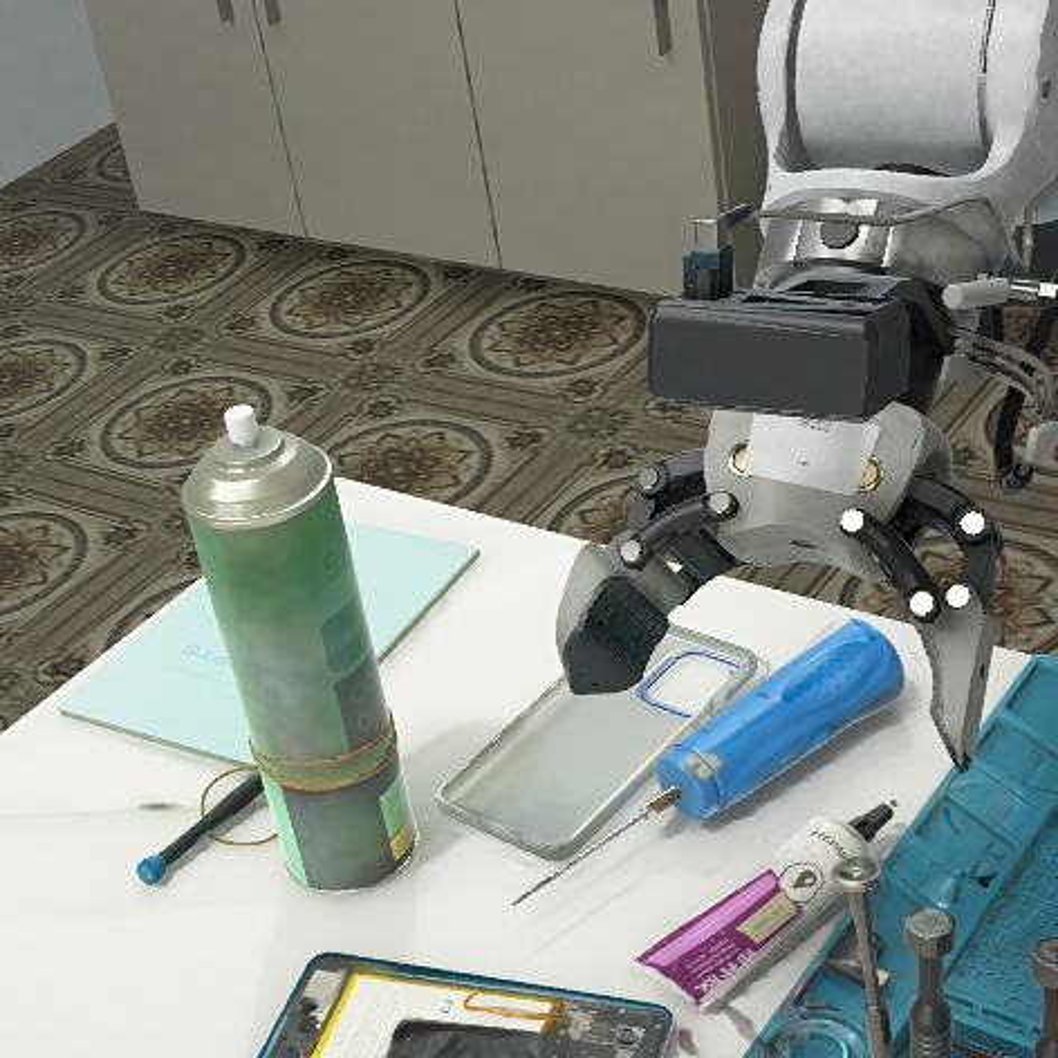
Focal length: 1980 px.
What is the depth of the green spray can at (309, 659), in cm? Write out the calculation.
Real span: about 6.2 cm
Endpoints: (233, 678), (372, 645)
Span in pixels = sqrt((372 - 233)^2 + (678 - 645)^2) = 143 px
Distance = focal length * real span / span in pixels = 1980 * 6.2 / 143 = 85.8 cm
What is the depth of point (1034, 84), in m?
0.631
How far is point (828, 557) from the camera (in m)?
0.651
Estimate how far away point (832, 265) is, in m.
0.639
